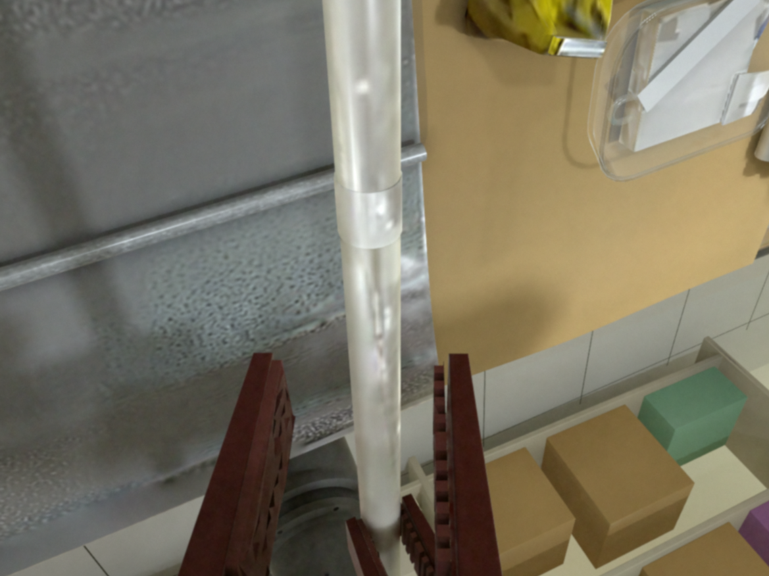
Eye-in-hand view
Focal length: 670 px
Operator: Measured only along the gripper's pointing direction, how far away from the fingertips is the thin grey rod at (18, 276)? Give it in mm. Reply in plain English.
Robot: Looks like 126 millimetres.
Operator: In this wrist-cam shot, is the thin grey rod at (18, 276) on the left or the right side of the fingers? Reply in plain English.
Robot: Going by the photo, left.
Operator: What's the remaining forward stroke to the point at (164, 381)? Give it in mm. Reply in plain English.
Robot: It's 151 millimetres.
Operator: find the forward offset of the point at (549, 182) from the fingertips along the approach axis
Give it in mm. Reply in plain English.
Robot: About 258 millimetres.
Operator: How far forward is the point at (589, 235), measured from the fingertips along where the gripper points? Give it in mm. Reply in plain English.
Robot: About 275 millimetres.
